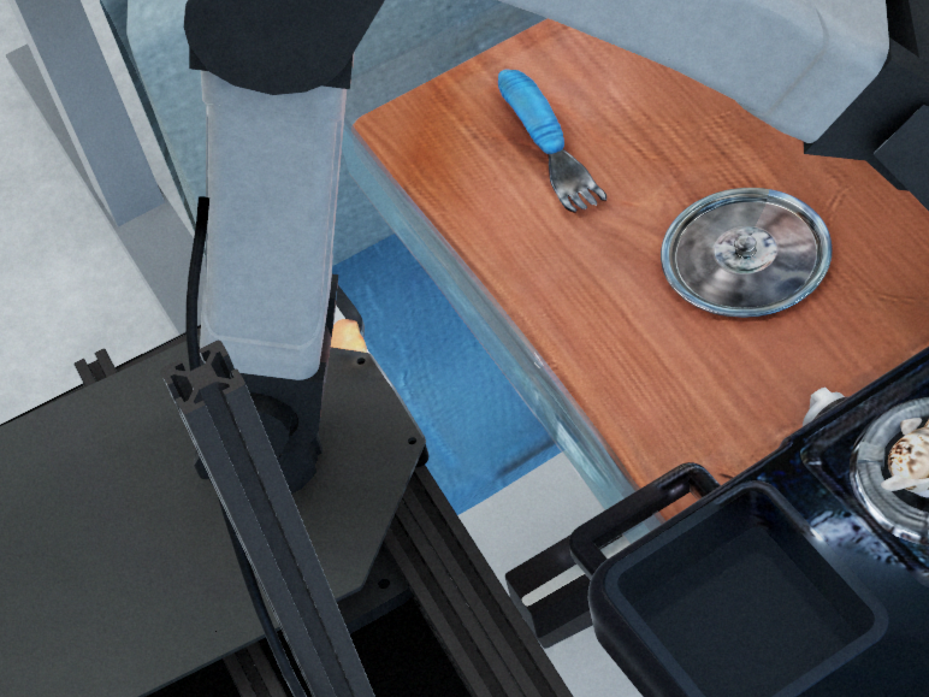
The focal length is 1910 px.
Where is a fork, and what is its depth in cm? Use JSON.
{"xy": [518, 96], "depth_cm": 120.7}
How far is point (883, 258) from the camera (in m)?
1.103
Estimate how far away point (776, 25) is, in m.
0.698
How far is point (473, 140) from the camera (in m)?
1.217
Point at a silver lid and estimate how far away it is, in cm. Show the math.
Location: (763, 240)
Edges: (660, 252), (831, 252)
Size in pixels = 831 - 660 = 171 px
Actual size ≈ 9.9 cm
Distance from the camera = focal length * actual size / size in pixels = 1910 * 9.9 / 171 = 110.6 cm
